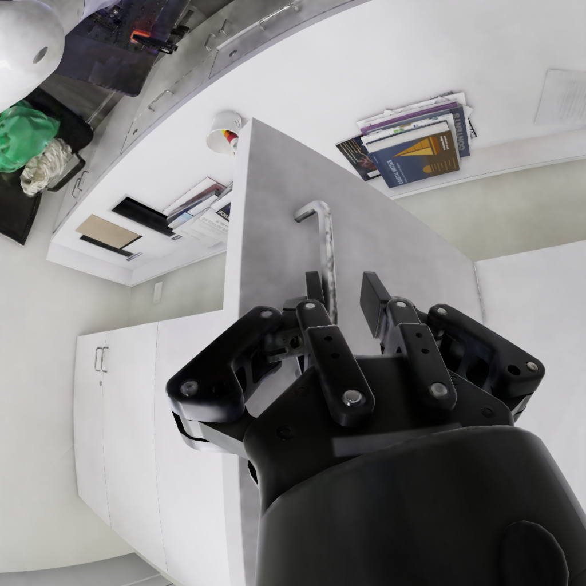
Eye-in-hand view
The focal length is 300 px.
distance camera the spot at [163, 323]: 89.8 cm.
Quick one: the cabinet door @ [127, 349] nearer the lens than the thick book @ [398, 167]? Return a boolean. False
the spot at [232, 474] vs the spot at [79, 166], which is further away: The spot at [79, 166].
